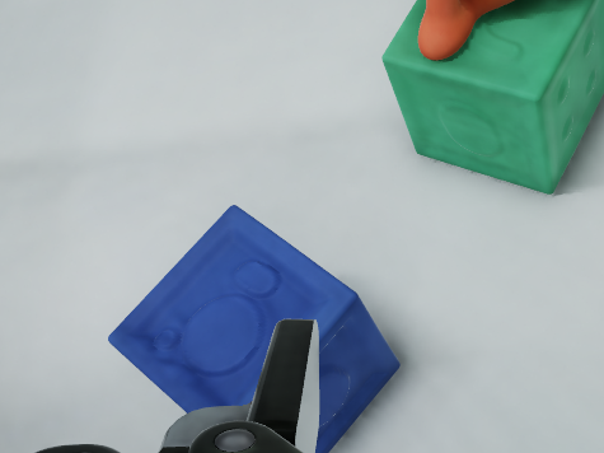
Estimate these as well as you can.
lens-to-point at <163, 143> distance: 36.5 centimetres
camera-to-green block @ <541, 97> distance: 25.1 centimetres
Euclidean distance the green block @ <541, 97> to the point at <318, 90>: 12.0 centimetres
Euclidean the point at <457, 225>–the point at <163, 143>: 13.0 centimetres
the point at <318, 90> depth value: 35.2 centimetres
deeper of the point at <42, 248> and the point at <370, 283>: the point at <42, 248>
the point at <549, 47> observed depth: 25.8 centimetres
the point at <457, 225> camera distance: 30.1 centimetres
